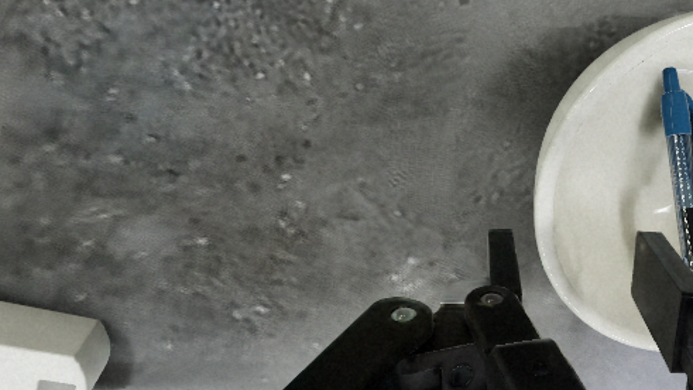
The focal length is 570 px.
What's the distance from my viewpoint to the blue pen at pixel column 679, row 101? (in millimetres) 195 millimetres
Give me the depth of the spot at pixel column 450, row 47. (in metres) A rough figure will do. 0.22 metres
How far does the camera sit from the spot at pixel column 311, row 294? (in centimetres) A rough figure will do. 27 centimetres
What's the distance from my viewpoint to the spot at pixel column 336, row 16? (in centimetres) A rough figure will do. 22 centimetres
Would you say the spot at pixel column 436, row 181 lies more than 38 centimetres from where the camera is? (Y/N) N
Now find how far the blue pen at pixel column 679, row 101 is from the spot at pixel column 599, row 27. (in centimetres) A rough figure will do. 4 centimetres
